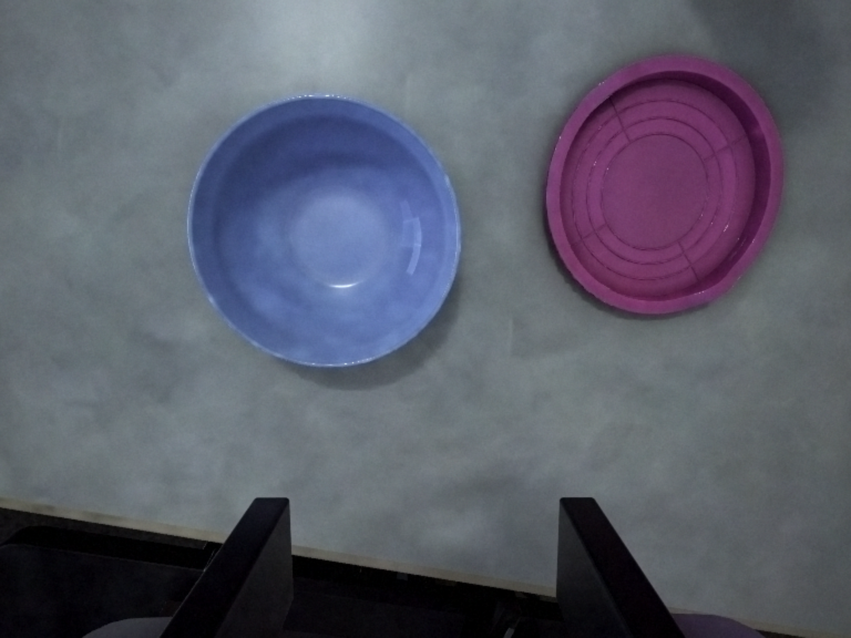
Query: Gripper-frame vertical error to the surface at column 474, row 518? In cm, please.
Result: 15.7 cm down
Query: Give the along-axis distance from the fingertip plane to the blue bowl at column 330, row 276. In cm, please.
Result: about 24.6 cm
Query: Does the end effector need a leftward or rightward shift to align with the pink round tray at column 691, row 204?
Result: right
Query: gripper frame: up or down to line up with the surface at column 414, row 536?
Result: down
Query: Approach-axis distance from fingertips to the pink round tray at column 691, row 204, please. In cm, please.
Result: about 27.3 cm
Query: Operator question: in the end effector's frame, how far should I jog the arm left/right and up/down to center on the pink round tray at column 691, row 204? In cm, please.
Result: 20.1 cm to the right / 9.7 cm up
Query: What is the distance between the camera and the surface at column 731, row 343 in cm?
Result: about 38.2 cm
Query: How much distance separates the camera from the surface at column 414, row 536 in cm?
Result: about 38.7 cm
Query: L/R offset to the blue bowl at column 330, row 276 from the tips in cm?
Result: 6.6 cm to the left
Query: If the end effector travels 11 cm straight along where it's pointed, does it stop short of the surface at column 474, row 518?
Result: yes
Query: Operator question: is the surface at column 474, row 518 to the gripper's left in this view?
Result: no
